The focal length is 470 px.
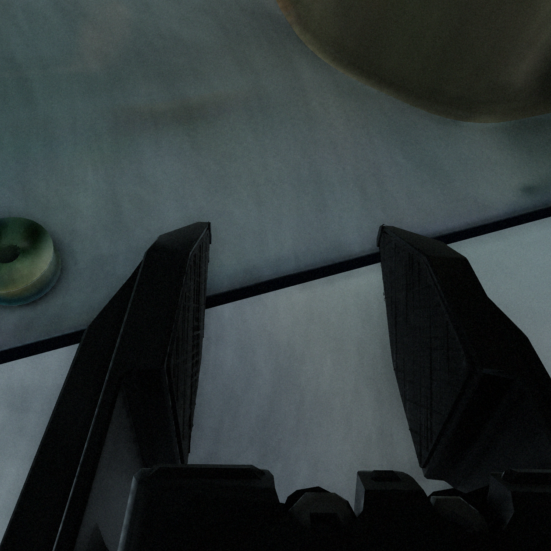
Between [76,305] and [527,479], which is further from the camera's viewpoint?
[76,305]

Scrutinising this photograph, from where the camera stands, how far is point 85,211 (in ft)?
0.427

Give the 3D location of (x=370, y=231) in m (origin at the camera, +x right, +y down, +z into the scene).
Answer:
(0.028, -0.013, 0.140)

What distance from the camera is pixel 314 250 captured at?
0.134 m

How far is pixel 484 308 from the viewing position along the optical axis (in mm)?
70

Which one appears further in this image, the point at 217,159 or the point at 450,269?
the point at 217,159

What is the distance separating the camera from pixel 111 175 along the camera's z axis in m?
0.137

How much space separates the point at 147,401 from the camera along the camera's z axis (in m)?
0.063

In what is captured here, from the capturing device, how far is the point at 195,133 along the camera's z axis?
5.86 inches

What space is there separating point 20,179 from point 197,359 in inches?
3.28

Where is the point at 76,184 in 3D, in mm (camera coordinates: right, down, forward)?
(-57, -26, 134)

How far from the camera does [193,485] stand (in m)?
0.031

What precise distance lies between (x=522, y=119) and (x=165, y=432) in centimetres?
17.1

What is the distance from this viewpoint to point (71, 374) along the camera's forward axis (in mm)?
65

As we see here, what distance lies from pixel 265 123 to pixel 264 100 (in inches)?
0.42

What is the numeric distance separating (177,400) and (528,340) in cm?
5.5

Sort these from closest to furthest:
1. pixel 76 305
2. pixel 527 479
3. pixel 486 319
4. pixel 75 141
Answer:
1. pixel 527 479
2. pixel 486 319
3. pixel 76 305
4. pixel 75 141

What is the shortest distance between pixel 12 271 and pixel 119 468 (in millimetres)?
72

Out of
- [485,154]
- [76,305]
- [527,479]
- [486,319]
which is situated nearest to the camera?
[527,479]

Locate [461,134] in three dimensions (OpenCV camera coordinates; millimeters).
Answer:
(65, -49, 166)

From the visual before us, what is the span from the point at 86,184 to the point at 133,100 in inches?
1.43

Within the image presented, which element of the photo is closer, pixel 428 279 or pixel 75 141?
pixel 428 279

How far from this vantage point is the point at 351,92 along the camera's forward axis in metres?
0.168
